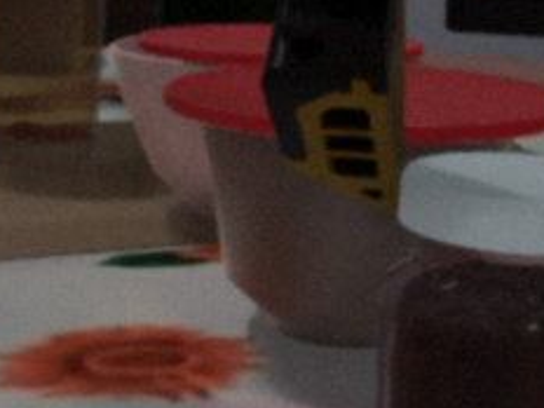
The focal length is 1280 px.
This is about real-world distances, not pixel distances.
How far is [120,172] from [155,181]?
0.091 ft

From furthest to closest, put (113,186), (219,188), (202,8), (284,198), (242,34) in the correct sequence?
(202,8) → (113,186) → (242,34) → (219,188) → (284,198)

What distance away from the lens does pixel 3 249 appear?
52.1 centimetres

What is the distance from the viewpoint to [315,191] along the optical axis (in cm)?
38.6

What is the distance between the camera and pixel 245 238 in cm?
40.9

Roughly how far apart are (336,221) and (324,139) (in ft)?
0.37

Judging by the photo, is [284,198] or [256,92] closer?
[284,198]

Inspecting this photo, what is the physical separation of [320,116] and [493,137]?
0.370 ft

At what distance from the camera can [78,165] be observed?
26.61 inches

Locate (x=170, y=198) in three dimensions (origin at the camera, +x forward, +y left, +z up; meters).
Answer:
(0.610, 0.048, 0.003)

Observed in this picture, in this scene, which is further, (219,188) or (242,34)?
(242,34)

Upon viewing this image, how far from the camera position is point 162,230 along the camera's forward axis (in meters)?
0.55

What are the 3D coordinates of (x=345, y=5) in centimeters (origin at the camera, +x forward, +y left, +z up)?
(24.8, -1.4, 3.9)

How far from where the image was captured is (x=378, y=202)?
0.30 m

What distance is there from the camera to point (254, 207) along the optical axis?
1.315 ft

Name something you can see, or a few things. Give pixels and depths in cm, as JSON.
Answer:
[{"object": "red-lidded tub", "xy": [465, 99], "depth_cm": 41.7}, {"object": "tumbler", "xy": [38, 17], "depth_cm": 63.5}]

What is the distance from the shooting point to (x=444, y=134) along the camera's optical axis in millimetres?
361

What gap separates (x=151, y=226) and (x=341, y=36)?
325 millimetres
